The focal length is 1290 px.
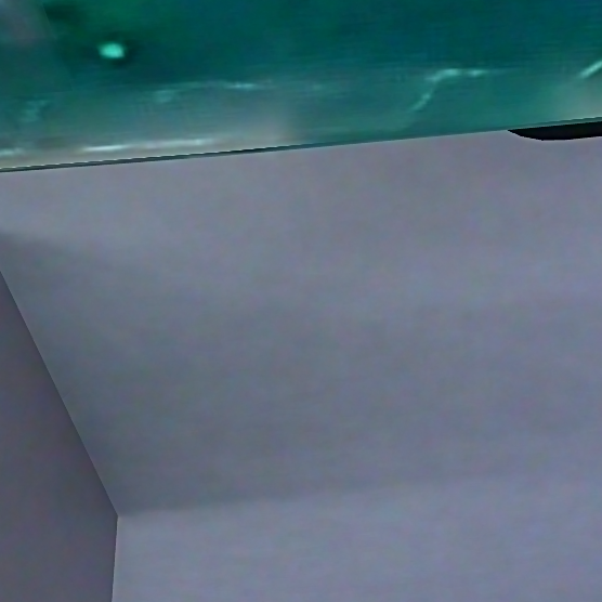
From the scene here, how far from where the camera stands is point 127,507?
6.500 ft

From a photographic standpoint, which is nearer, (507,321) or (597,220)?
(597,220)

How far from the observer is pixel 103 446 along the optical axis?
6.026 ft

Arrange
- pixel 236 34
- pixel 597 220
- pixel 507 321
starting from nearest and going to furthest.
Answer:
1. pixel 236 34
2. pixel 597 220
3. pixel 507 321

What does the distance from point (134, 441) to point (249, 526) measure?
12.15 inches

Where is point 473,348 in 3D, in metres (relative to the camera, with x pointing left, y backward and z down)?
(-0.223, -1.666, 0.061)

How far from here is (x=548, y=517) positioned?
2.04m

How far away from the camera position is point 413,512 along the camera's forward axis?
6.628 ft

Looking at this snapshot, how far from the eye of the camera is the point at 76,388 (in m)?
1.72

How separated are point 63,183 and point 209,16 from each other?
3.782 ft

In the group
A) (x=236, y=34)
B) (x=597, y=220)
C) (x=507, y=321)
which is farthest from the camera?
(x=507, y=321)

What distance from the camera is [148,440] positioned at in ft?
5.99

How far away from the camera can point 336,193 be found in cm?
142.0

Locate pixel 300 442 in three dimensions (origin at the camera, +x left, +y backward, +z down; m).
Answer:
(0.001, -1.842, 0.202)

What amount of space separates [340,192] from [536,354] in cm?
41.8

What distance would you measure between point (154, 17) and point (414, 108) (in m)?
0.06

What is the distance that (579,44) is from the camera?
0.28m

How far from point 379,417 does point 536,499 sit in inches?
14.04

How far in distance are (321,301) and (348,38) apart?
1.30 m

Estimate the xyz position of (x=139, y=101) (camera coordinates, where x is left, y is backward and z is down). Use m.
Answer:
(0.037, -0.289, -0.045)

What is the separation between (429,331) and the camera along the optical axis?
64.36 inches

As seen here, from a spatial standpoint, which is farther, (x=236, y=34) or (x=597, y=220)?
(x=597, y=220)
